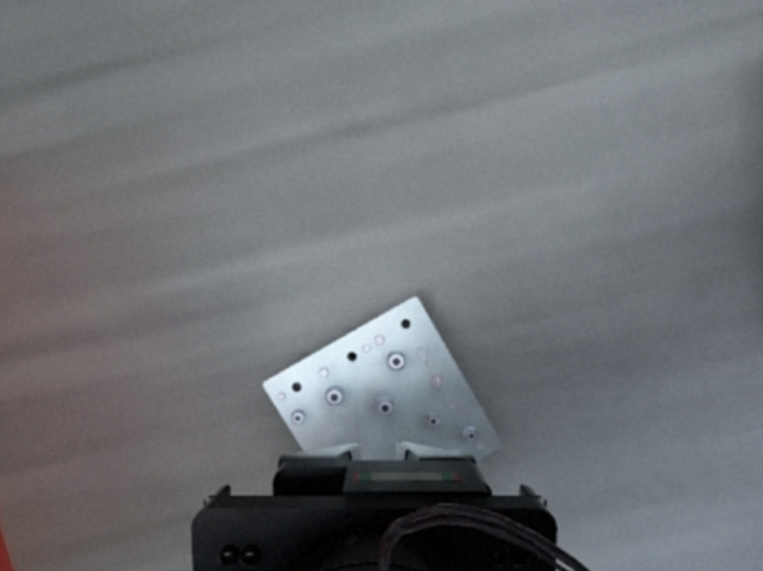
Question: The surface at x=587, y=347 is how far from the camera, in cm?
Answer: It's roughly 26.1 centimetres from the lens.

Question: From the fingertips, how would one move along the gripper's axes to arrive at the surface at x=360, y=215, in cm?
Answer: About 1.6 centimetres left, 14.8 centimetres up and 6.5 centimetres forward.

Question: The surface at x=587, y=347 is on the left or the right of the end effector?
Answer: The answer is right.

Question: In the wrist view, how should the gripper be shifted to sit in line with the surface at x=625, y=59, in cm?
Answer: Correction is 16.7 centimetres right and 25.2 centimetres up.

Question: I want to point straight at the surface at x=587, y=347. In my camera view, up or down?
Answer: Up, in its own frame.

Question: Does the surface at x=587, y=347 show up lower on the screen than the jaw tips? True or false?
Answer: False.

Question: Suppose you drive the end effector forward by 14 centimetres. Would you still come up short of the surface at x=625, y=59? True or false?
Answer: False

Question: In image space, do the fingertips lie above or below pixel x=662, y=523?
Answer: The fingertips appear above pixel x=662, y=523 in the image.

